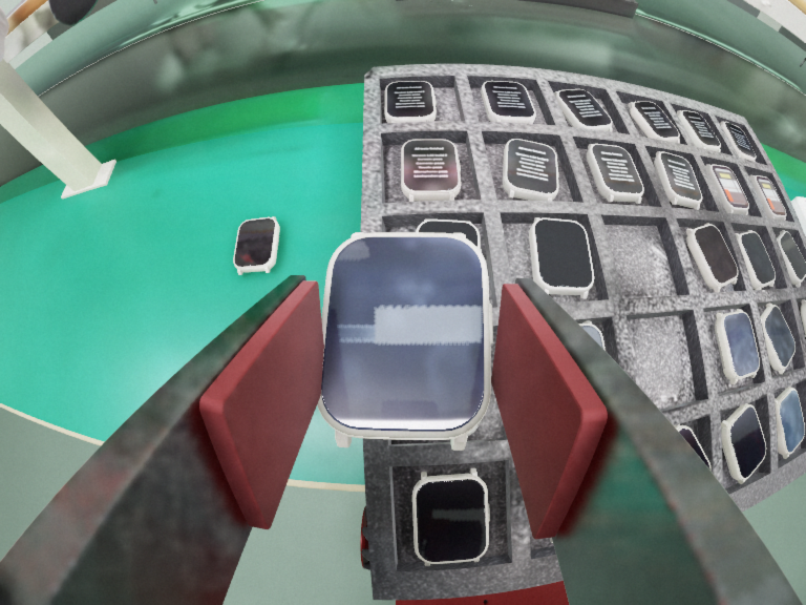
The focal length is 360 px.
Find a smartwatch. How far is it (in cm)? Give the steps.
Pixel: (420, 311)
Opposite edges: (403, 440), (408, 232)
Apparent span = √((408 − 403)² + (440 − 232)²) = 208 px
Real span ≈ 4.6 cm
Distance from the camera = focal length × real span ÷ apparent span = 360 × 4.6 ÷ 208 = 8.0 cm
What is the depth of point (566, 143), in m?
0.23
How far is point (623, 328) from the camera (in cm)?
18.3
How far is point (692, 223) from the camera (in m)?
0.21
